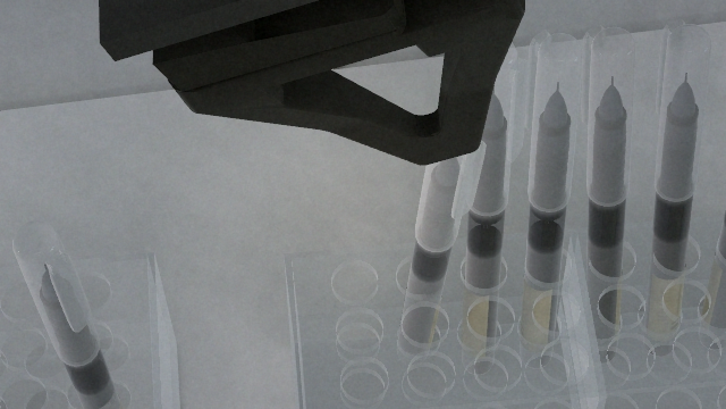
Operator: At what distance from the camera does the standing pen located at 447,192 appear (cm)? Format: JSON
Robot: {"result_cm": 41.5}
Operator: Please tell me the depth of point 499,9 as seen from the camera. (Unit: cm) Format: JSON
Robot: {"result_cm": 30.9}
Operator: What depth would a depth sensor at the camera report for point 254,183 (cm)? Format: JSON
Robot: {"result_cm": 55.5}
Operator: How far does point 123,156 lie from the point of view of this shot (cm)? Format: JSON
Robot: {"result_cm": 56.2}
